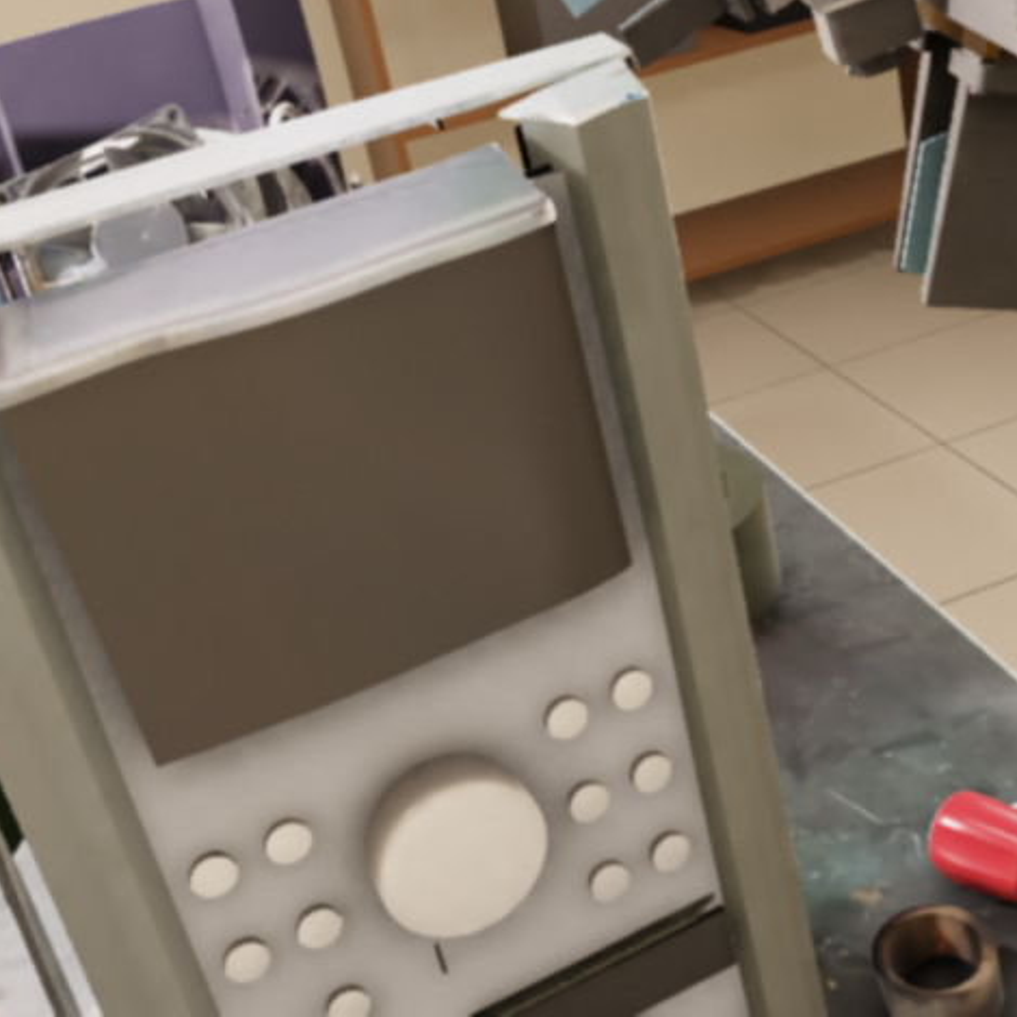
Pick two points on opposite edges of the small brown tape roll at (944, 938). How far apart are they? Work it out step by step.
True size: about 3.6 cm
Opposite edges: (872, 960), (997, 960)
Size in the image = 997 - 872 = 125 px
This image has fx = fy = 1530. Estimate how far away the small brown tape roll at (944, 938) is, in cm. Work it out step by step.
Depth = focal length * true size / size in the image = 1530 * 3.6 / 125 = 44.1 cm
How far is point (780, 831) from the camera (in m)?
0.418
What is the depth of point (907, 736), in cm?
58.9
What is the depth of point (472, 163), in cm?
33.1
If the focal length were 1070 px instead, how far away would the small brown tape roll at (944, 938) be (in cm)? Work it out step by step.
Depth = focal length * true size / size in the image = 1070 * 3.6 / 125 = 30.8 cm
